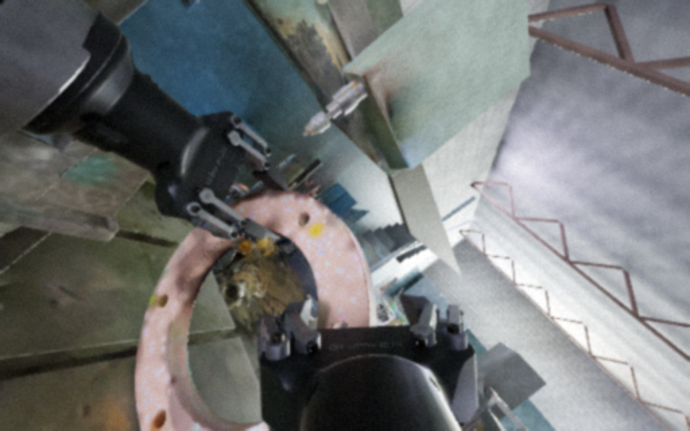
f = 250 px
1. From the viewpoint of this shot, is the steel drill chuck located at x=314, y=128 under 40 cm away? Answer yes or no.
No
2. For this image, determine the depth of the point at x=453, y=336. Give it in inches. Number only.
4.2
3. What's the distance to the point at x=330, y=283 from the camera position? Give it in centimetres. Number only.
21.2
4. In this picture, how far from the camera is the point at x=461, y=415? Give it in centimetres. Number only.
9.5
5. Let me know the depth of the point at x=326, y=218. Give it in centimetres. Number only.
23.9
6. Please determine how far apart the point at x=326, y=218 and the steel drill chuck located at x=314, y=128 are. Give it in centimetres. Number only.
69.7
